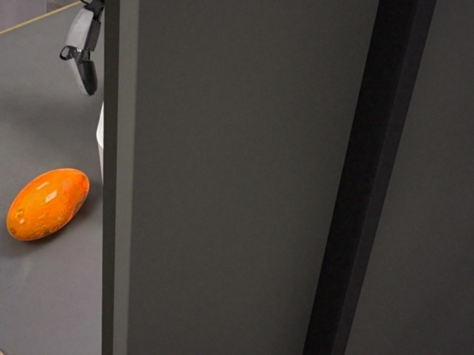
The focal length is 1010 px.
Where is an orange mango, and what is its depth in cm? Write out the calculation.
Pixel: (60, 194)
Edges: (27, 184), (66, 223)
Size in the image = sqrt((66 - 27)**2 + (223 - 184)**2) = 55 px
Physical size ~ 6.2 cm
Depth = focal length * physical size / size in the image = 1010 * 6.2 / 55 = 113.9 cm
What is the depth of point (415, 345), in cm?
103.8
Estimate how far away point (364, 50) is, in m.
0.601
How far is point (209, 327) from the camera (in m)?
0.643
